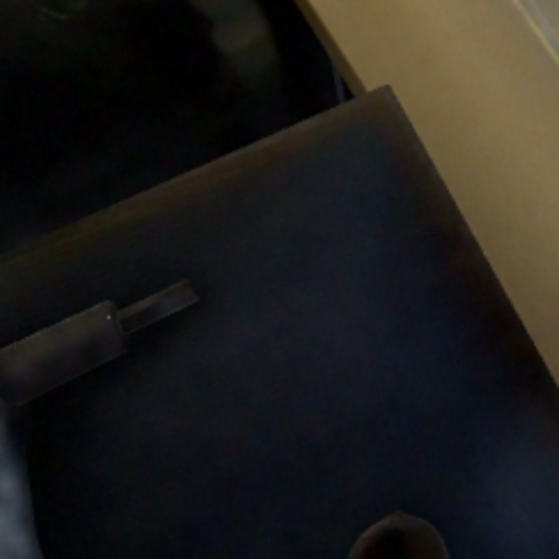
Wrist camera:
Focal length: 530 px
From the camera, how far is point <319, 117>?
(A) 0.139 m
(B) 0.292 m
=> A
does point <156, 431> sit closer to the lens than point <438, 539> does
(A) Yes
(B) No
=> B
Along the viewing direction, how far away is point <491, 273>?
(A) 0.122 m
(B) 0.032 m
(C) 0.063 m
(D) 0.017 m
=> A
